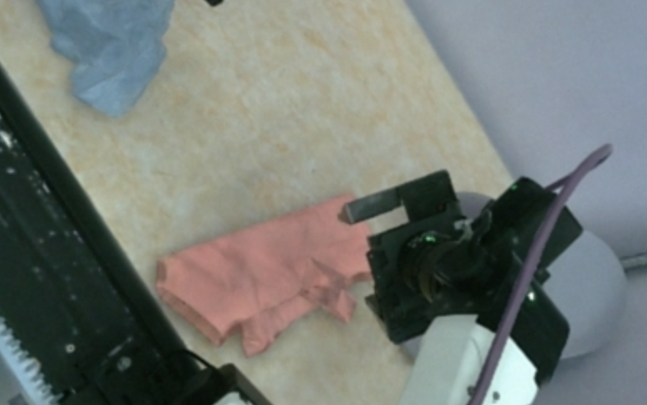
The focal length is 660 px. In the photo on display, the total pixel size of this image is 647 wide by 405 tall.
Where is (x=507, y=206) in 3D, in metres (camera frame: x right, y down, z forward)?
(0.142, 0.003, 0.518)

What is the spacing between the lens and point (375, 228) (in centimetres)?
98.5

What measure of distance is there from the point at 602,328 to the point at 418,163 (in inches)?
14.28

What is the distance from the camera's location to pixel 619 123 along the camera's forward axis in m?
1.067

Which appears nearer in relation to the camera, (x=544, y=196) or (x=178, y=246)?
(x=544, y=196)

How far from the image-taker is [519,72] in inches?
44.42

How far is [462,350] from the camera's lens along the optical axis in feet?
1.330

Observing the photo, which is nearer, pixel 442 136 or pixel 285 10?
pixel 285 10

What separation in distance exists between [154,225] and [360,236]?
0.296 m

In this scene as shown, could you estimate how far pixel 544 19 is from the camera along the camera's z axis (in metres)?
1.057

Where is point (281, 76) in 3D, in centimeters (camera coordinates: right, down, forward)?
(-6.1, -18.5, 95.8)

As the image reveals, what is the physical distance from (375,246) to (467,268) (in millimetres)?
171

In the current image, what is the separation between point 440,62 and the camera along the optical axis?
3.930 feet

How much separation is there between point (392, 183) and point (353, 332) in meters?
0.250

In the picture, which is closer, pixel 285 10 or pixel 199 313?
pixel 199 313

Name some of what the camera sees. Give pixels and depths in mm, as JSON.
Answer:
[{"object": "pink cloth", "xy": [244, 297], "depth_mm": 793}]

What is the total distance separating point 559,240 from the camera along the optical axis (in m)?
0.498

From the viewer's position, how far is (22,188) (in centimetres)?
69.1
